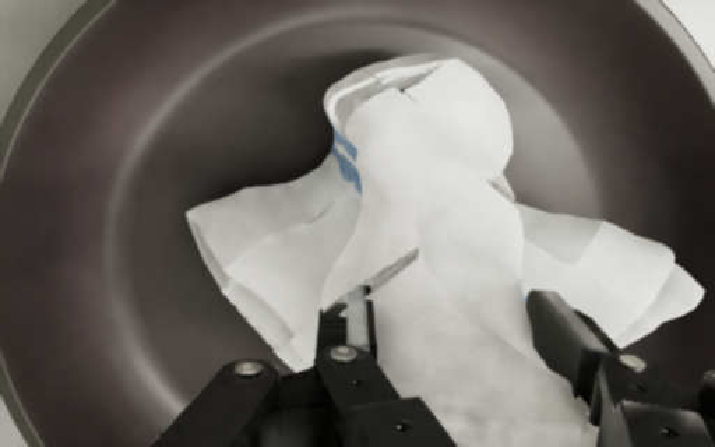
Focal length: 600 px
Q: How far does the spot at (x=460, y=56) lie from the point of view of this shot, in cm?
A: Estimated at 26.3 cm.
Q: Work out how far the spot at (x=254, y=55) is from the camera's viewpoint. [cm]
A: Approximately 26.0 cm.
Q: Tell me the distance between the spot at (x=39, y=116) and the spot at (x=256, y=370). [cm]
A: ~15.9 cm
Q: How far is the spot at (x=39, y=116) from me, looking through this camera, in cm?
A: It's about 21.8 cm away.
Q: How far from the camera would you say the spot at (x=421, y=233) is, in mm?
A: The depth is 166 mm.
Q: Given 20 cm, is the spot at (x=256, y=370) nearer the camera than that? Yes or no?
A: Yes
